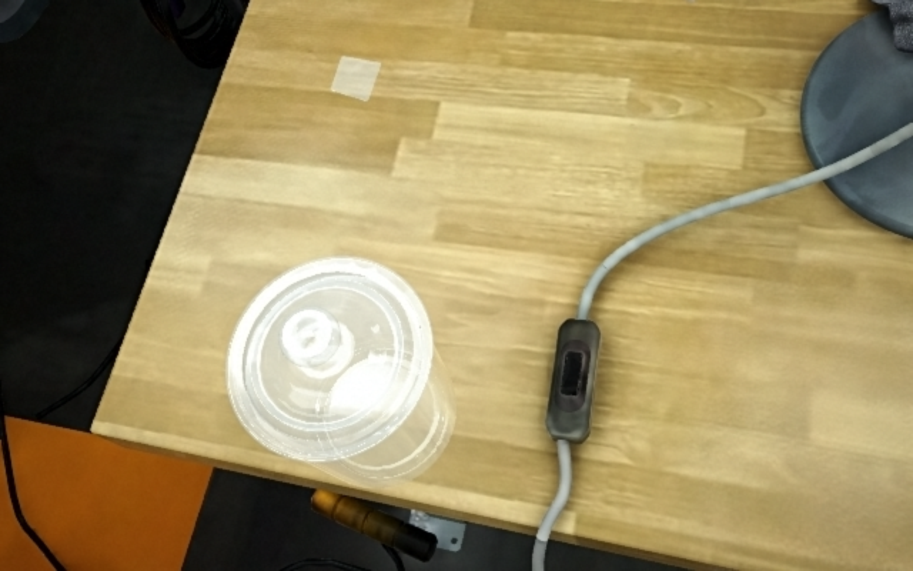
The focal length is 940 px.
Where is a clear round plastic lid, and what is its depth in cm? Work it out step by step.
Location: (314, 329)
Edges: (251, 436), (406, 282)
Span in the image = √((406 - 251)² + (436 - 282)²) = 218 px
Actual span ≈ 9.3 cm
Depth = focal length · actual span / span in the image = 940 · 9.3 / 218 = 40.1 cm
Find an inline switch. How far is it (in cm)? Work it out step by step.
Location: (582, 357)
Edges: (565, 439), (583, 319)
Span in the image = √((583 - 565)² + (439 - 319)²) = 121 px
Actual span ≈ 6.2 cm
Depth = focal length · actual span / span in the image = 940 · 6.2 / 121 = 48.2 cm
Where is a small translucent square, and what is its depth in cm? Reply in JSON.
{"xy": [358, 74], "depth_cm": 58.2}
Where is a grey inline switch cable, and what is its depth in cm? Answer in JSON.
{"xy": [562, 444], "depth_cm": 46.1}
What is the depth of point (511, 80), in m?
0.562
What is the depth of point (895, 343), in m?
0.460
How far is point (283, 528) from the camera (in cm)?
124.6
